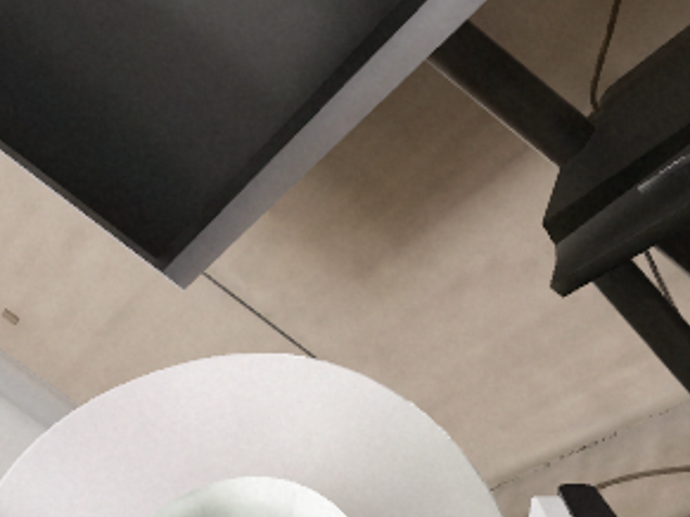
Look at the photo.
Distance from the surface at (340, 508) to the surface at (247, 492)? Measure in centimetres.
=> 1.3 centimetres
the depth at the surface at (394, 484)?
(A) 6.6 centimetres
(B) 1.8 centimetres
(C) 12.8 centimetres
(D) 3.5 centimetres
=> (C) 12.8 centimetres
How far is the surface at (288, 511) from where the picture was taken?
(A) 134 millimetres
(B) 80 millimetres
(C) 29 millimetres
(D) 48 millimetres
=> (A) 134 millimetres
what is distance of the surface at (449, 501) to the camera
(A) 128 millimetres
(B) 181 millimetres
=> (A) 128 millimetres
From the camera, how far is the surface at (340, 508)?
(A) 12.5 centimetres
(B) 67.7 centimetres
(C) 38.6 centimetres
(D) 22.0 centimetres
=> (A) 12.5 centimetres
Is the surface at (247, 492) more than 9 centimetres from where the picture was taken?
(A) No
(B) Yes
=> (B) Yes
